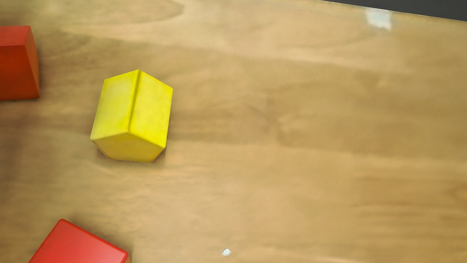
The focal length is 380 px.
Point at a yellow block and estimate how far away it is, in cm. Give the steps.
Location: (140, 104)
Edge pixels: (125, 160), (137, 69)
Size in the image = sqrt((137 - 125)^2 + (160 - 69)^2) = 92 px
True size: about 5.3 cm
Depth = focal length * true size / size in the image = 380 * 5.3 / 92 = 21.9 cm
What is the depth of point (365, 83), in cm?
29.7
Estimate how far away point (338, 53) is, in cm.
30.7
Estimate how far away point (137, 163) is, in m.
0.226
